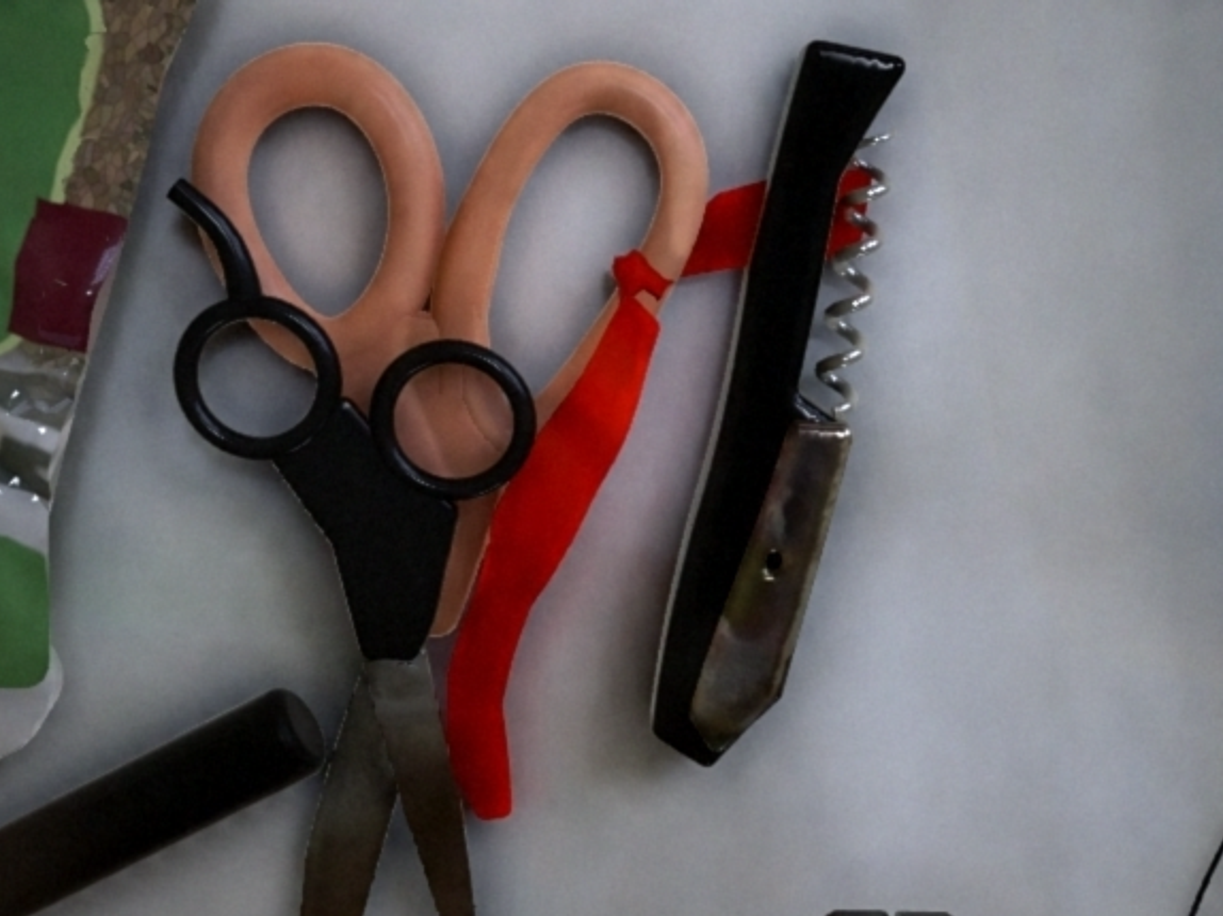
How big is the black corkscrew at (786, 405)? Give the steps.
Physical span ≈ 12.7 cm
Edges: (704, 766), (868, 49)
Span in pixels = √((868 - 704)² + (766 - 49)²) = 736 px
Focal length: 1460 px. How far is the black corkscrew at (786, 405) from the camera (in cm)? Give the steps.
Depth = focal length × physical span / span in pixels = 1460 × 12.7 / 736 = 25.2 cm
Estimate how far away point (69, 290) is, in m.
0.230
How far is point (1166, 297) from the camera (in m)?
0.265
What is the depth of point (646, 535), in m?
0.275
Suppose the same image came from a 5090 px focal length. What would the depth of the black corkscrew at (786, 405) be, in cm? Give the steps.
Depth = focal length × physical span / span in pixels = 5090 × 12.7 / 736 = 87.8 cm
